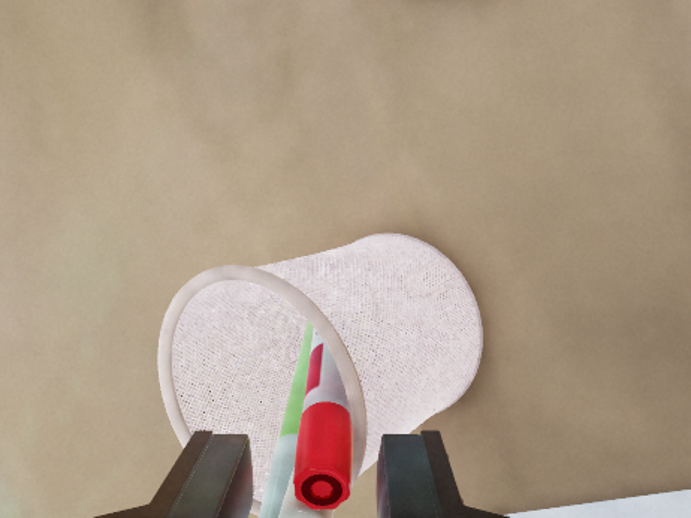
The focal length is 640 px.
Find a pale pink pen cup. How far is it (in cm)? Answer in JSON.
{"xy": [434, 367], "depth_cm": 23.2}
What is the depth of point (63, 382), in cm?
45.9
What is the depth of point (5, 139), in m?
0.417
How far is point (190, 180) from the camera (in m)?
0.333
